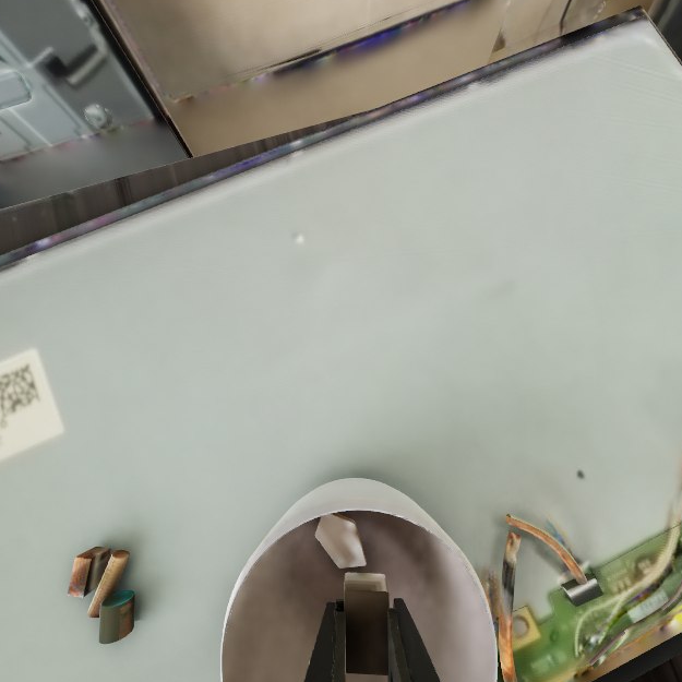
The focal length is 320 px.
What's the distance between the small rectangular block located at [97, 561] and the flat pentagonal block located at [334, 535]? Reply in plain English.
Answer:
About 10.5 centimetres apart.
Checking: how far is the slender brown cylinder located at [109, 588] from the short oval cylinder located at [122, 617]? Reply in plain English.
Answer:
roughly 1.3 centimetres
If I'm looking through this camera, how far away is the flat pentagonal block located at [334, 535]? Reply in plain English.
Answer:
13.0 centimetres.
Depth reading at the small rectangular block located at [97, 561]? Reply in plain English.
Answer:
13.8 centimetres.
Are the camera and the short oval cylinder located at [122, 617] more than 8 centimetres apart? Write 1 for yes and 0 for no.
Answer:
1
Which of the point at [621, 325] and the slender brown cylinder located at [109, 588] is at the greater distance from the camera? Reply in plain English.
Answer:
The point at [621, 325], I'd say.
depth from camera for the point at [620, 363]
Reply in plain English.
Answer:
It's about 15.5 centimetres away.
